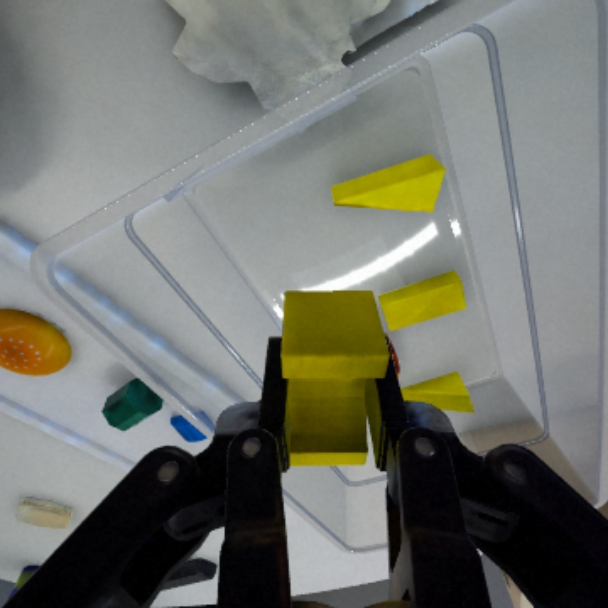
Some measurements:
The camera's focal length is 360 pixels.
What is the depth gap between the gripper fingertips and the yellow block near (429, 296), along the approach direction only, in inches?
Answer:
Approx. 4.9in
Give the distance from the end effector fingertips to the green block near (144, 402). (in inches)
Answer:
Approx. 9.7in
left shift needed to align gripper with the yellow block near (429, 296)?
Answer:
No
